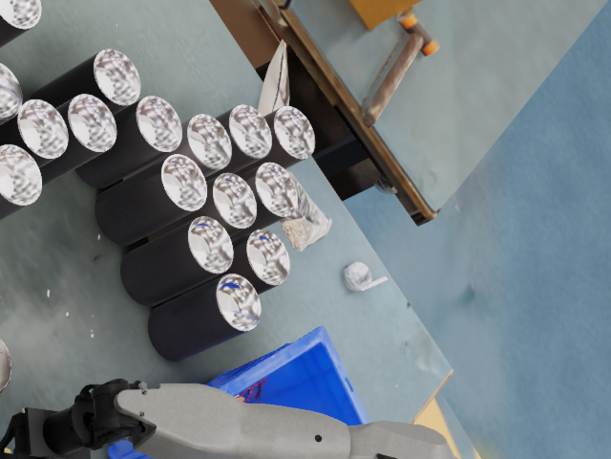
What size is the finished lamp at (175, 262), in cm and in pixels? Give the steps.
Actual size ≈ 17.7 cm
Opposite edges: (125, 288), (228, 236)
Size in pixels = sqrt((228 - 125)^2 + (288 - 236)^2) = 115 px
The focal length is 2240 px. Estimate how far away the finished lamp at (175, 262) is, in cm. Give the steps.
Depth = focal length * actual size / size in pixels = 2240 * 17.7 / 115 = 344.8 cm
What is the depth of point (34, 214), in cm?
328.1
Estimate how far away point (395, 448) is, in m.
3.02
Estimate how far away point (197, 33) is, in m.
3.67
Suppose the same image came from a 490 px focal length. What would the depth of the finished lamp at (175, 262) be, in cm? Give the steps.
Depth = focal length * actual size / size in pixels = 490 * 17.7 / 115 = 75.4 cm
